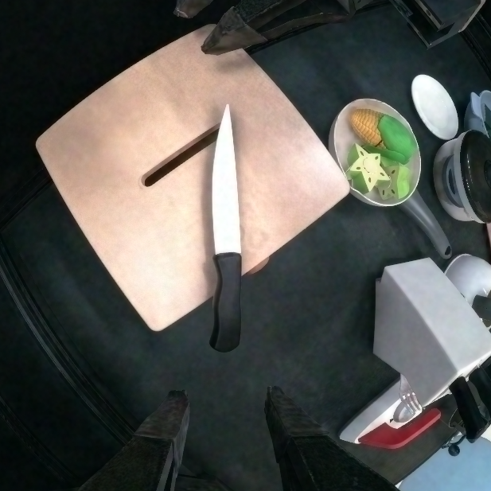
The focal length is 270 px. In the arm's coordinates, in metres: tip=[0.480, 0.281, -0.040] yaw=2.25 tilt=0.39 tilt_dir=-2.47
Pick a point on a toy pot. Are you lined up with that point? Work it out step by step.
Toy pot: pixel (450, 160)
Going straight down, the gripper lands at: (221, 350)
Error right in the image ≈ 0.264 m
Error up in the image ≈ 0.143 m
Image right, in the arm's axes = (cos(yaw), sin(yaw)) = (cos(2.25), sin(2.25)) = (-0.628, 0.778)
Image up, in the arm's axes = (-sin(yaw), cos(yaw)) = (-0.778, -0.628)
Move = error right * image right + error up * image up = 0.264 * (-0.628, 0.778) + 0.143 * (-0.778, -0.628) = (-0.277, 0.116) m
Goal = tip + move = (0.480, 0.281) + (-0.277, 0.116) = (0.203, 0.397) m
Distance to move = sqrt((-0.277)^2 + 0.116^2) = 0.300 m
Lined up (within 0.02 m)? 0.300 >= 0.02, so no
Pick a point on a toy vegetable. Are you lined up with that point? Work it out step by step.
Toy vegetable: pixel (386, 142)
Going straight down, the gripper lands at: (221, 350)
Error right in the image ≈ 0.171 m
Error up in the image ≈ 0.151 m
Image right, in the arm's axes = (cos(yaw), sin(yaw)) = (cos(2.25), sin(2.25)) = (-0.628, 0.778)
Image up, in the arm's axes = (-sin(yaw), cos(yaw)) = (-0.778, -0.628)
Move = error right * image right + error up * image up = 0.171 * (-0.628, 0.778) + 0.151 * (-0.778, -0.628) = (-0.225, 0.038) m
Goal = tip + move = (0.480, 0.281) + (-0.225, 0.038) = (0.255, 0.319) m
Distance to move = sqrt((-0.225)^2 + 0.038^2) = 0.228 m
Lined up (within 0.02 m)? 0.228 >= 0.02, so no
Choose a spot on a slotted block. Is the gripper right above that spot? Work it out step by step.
Slotted block: pixel (417, 295)
Going straight down, the gripper lands at: (221, 350)
Error right in the image ≈ 0.189 m
Error up in the image ≈ 0.003 m
Image right, in the arm's axes = (cos(yaw), sin(yaw)) = (cos(2.25), sin(2.25)) = (-0.628, 0.778)
Image up, in the arm's axes = (-sin(yaw), cos(yaw)) = (-0.778, -0.628)
Move = error right * image right + error up * image up = 0.189 * (-0.628, 0.778) + 0.003 * (-0.778, -0.628) = (-0.121, 0.145) m
Goal = tip + move = (0.480, 0.281) + (-0.121, 0.145) = (0.359, 0.426) m
Distance to move = sqrt((-0.121)^2 + 0.145^2) = 0.189 m
Lined up (within 0.02 m)? 0.189 >= 0.02, so no
